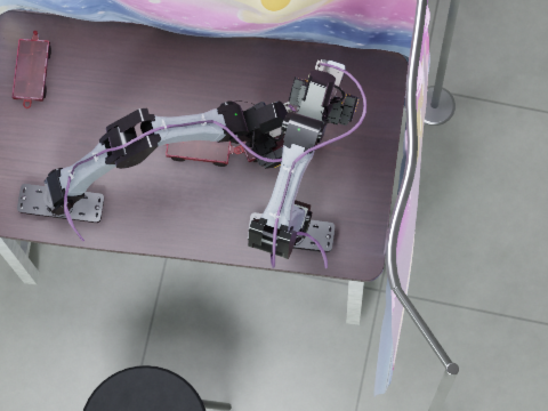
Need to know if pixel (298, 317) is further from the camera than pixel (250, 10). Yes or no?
Yes.
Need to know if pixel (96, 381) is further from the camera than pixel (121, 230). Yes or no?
Yes.
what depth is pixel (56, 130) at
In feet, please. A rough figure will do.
About 14 ft.
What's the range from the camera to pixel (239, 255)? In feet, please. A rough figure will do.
About 14 ft.
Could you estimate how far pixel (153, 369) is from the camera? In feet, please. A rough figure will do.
About 15 ft.
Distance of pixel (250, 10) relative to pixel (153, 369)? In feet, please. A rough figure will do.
About 3 ft.
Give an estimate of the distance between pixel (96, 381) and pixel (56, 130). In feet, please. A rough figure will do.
About 3 ft.
